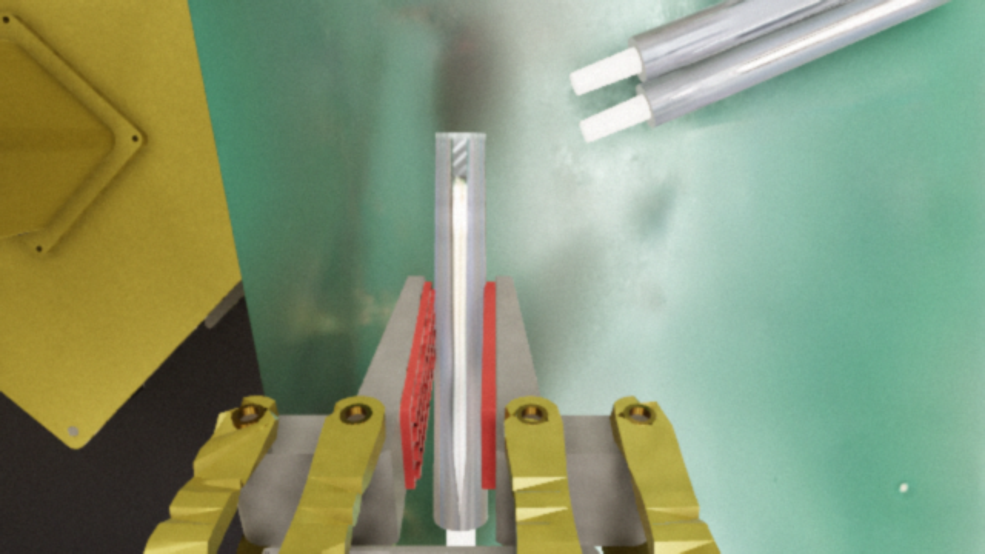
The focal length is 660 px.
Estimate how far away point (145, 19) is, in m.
0.658
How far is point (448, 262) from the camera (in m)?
0.173
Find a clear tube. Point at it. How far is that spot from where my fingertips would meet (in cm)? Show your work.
Where the fingertips would meet: pixel (460, 318), depth ≈ 18.3 cm
Clear tube: pixel (710, 37), depth ≈ 21.8 cm
Forward = object depth - fingertip depth = 21.8 - 18.3 = 3.5 cm
Right of the fingertips ≈ 8.1 cm
Down from the fingertips ≈ -9.0 cm
Straight-line distance = √(forward² + right² + down²) = √(3.5² + 8.1² + (-9.0)²) = 12.6 cm
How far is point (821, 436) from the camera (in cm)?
26.4
